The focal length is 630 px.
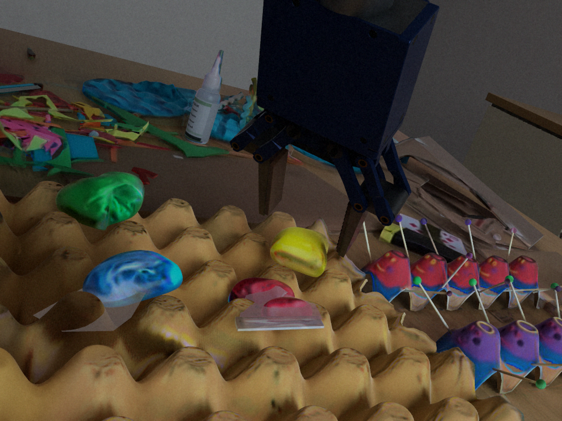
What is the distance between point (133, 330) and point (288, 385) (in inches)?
3.66

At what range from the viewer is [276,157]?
1.409 ft

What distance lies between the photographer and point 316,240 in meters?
0.467

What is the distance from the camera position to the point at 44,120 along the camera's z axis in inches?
27.93

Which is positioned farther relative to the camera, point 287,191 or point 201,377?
point 287,191

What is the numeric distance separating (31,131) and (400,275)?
14.95 inches

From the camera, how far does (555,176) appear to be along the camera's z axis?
146.8cm

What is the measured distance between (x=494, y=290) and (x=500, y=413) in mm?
258

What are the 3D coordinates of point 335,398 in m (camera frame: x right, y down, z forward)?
(0.031, 0.109, 0.366)

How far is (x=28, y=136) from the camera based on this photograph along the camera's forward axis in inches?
23.90

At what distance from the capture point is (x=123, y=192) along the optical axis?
1.432 feet

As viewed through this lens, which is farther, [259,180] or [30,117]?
[30,117]

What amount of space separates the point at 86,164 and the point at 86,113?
0.179 meters

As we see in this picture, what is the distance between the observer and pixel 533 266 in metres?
0.655

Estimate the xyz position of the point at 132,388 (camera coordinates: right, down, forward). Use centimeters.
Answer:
(-7.3, 8.8, 31.1)

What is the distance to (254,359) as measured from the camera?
350 mm

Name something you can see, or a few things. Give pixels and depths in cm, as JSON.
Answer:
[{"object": "white glue bottle", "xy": [201, 111], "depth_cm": 80.7}, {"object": "small pink packet", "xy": [297, 312], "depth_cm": 38.6}, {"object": "blue pouch", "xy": [145, 280], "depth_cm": 35.9}]

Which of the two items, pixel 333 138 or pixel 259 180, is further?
pixel 259 180
